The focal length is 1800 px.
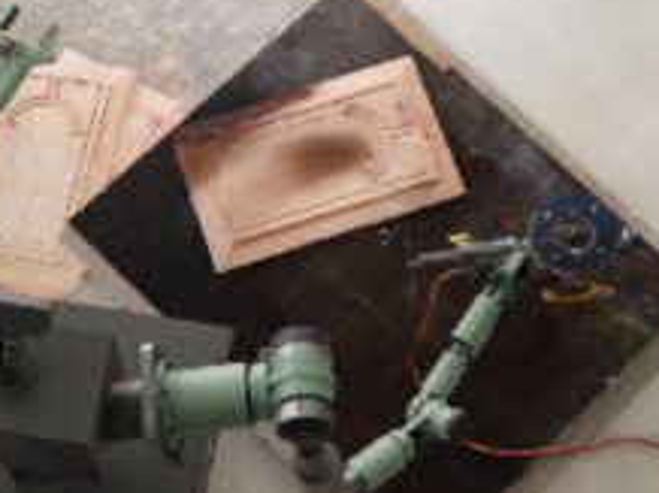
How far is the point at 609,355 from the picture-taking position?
11.029 ft

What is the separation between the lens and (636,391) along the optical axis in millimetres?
3364

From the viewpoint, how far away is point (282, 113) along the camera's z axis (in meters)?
3.504

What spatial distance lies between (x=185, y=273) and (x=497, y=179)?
2.059ft

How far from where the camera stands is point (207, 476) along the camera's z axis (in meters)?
3.006

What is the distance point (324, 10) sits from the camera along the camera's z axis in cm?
360.7

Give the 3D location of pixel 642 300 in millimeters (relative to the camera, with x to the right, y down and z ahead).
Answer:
(594, 104, 3401)

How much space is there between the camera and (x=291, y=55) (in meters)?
3.570

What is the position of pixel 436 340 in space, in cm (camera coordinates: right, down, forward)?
(20.1, 17.5, 336.7)

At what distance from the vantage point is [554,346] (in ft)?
11.044

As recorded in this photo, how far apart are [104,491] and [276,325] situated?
1.950ft

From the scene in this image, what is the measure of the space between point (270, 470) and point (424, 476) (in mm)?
282

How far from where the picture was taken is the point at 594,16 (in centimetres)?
364.6

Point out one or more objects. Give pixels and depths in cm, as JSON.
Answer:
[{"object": "light wooden door panel", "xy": [261, 204], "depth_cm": 343.5}]
